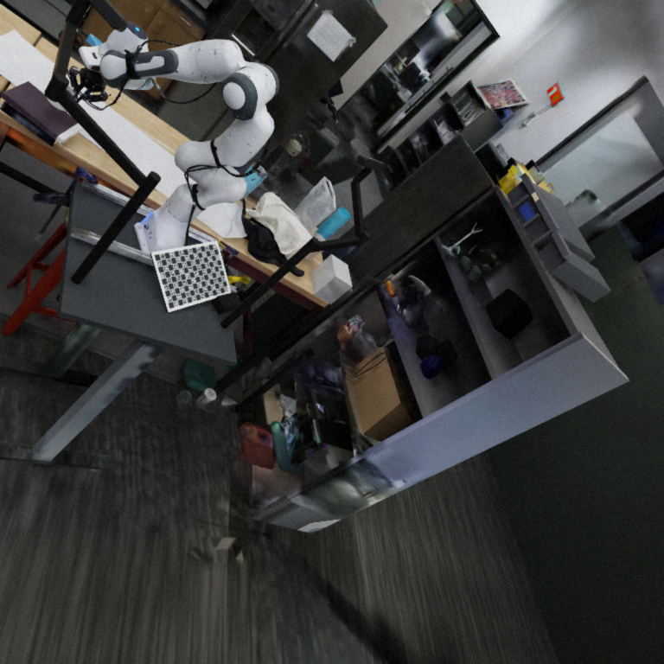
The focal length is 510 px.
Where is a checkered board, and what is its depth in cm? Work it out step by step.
Location: (197, 284)
Edge pixels: (183, 246), (199, 302)
Apparent size = √((199 - 183)² + (302 - 246)²) = 58 px
Physical size ≈ 20.0 cm
Distance from the camera = focal length · physical size / apparent size = 510 · 20.0 / 58 = 175.9 cm
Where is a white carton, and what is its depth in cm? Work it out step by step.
Location: (338, 275)
Edge pixels: (318, 265), (343, 293)
Apparent size = √((343 - 318)² + (293 - 265)²) = 38 px
Physical size ≈ 19.6 cm
Distance from the camera = focal length · physical size / apparent size = 510 · 19.6 / 38 = 263.1 cm
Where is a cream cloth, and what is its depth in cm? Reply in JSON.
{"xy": [281, 221], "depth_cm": 229.0}
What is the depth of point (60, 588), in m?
1.932
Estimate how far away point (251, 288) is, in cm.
315.6
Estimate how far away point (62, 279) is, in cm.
146.0
